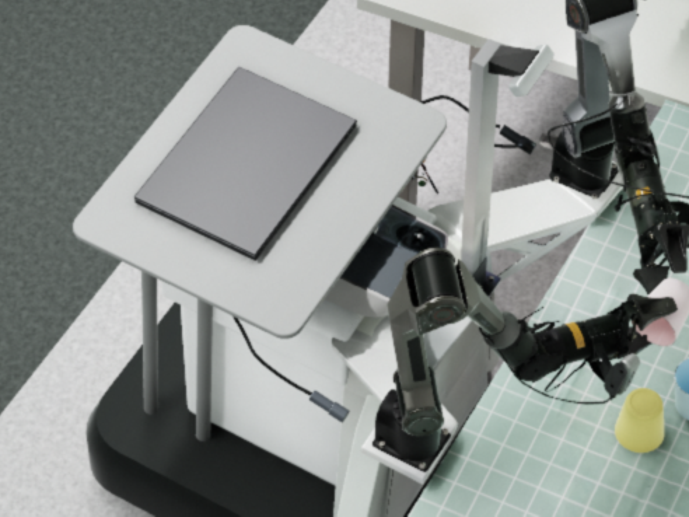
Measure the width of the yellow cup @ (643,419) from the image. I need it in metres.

~0.07m

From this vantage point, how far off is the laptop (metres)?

~4.22m

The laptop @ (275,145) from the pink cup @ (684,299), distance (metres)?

~0.74m

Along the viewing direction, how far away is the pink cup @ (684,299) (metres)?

~3.86m

